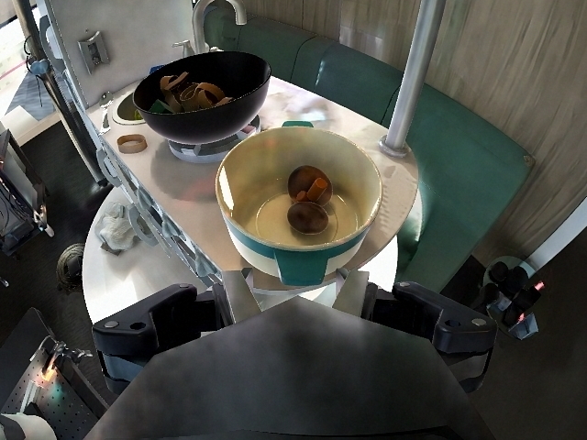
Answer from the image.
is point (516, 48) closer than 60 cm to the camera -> No.
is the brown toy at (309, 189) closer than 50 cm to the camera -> Yes.
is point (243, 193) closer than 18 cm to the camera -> No.
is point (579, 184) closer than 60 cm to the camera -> No.
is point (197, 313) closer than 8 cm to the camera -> No.
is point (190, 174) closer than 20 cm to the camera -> No.
